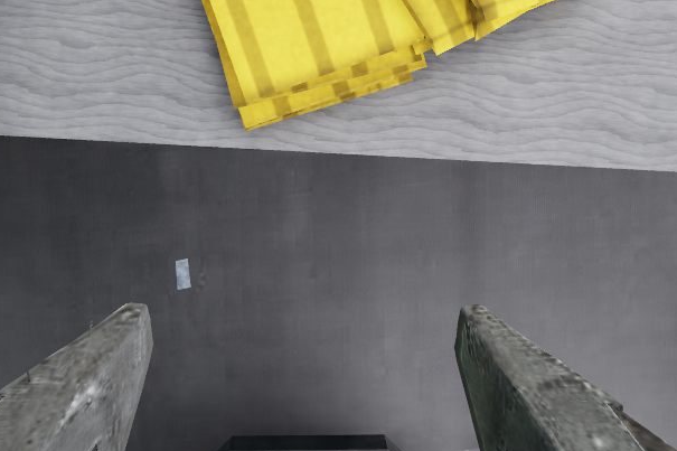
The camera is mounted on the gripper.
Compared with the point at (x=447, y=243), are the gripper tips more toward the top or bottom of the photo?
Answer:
bottom
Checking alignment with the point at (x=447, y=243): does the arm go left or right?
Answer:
right
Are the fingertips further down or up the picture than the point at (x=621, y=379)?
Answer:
up
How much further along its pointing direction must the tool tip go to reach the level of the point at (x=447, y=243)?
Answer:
236mm
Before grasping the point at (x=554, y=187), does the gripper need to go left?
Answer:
no
